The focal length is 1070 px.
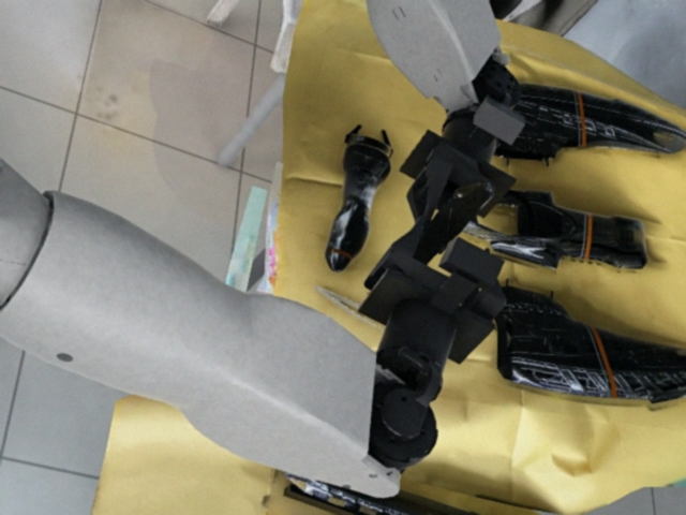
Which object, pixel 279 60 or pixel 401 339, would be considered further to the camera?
pixel 279 60

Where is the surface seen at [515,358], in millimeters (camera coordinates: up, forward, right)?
(-112, 1177, 190)

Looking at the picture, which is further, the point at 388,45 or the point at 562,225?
the point at 562,225

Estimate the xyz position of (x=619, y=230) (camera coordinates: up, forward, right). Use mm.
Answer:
(33, 1292, 334)

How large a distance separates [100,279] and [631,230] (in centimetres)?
81.4

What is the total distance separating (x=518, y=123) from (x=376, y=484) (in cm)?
38.4

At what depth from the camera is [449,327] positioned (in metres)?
0.88

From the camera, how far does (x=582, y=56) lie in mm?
1508

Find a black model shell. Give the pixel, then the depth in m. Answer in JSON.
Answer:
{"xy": [356, 222], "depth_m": 1.193}

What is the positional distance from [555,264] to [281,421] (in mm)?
613

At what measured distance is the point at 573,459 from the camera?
46.50 inches

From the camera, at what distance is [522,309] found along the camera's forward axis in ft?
3.98

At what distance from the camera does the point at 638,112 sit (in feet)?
4.60

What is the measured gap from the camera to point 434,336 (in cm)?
86.5

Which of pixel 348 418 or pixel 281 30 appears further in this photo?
pixel 281 30

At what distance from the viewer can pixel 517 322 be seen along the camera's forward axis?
1.20 m

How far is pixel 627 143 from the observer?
4.531 ft

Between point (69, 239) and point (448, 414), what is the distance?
0.60 meters
